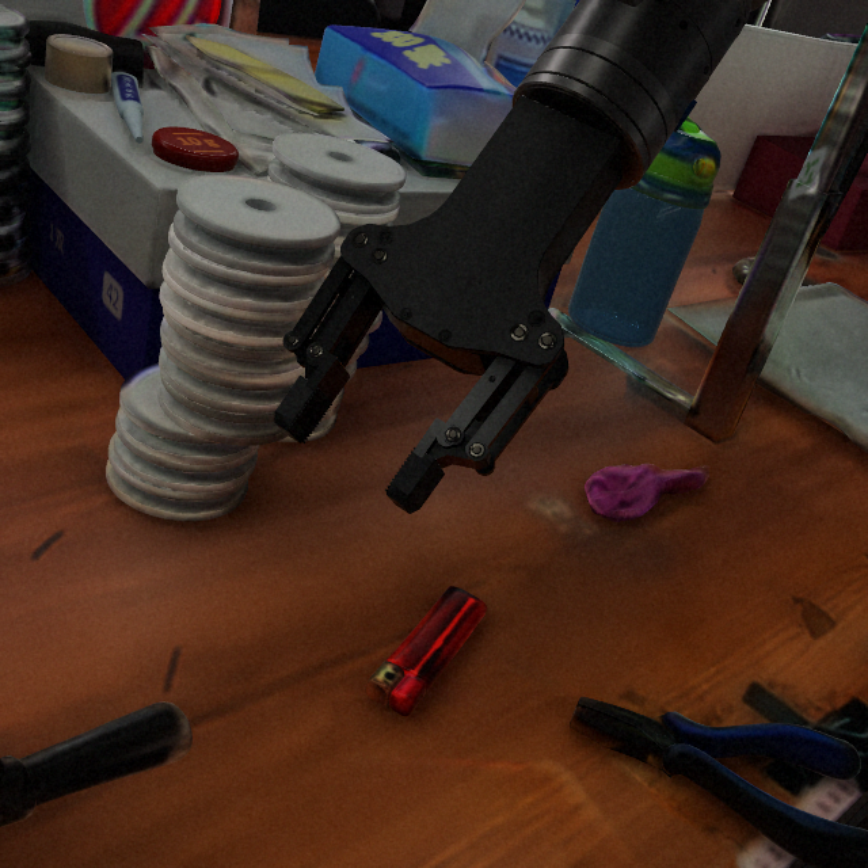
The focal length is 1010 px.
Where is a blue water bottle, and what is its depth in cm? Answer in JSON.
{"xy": [648, 258], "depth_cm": 75.5}
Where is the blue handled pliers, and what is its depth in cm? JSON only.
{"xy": [802, 745], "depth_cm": 43.0}
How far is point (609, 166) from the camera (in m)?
0.359
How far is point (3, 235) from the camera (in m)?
0.607
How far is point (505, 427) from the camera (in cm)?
35.0
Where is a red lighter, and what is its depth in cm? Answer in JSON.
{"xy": [395, 686], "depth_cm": 40.9}
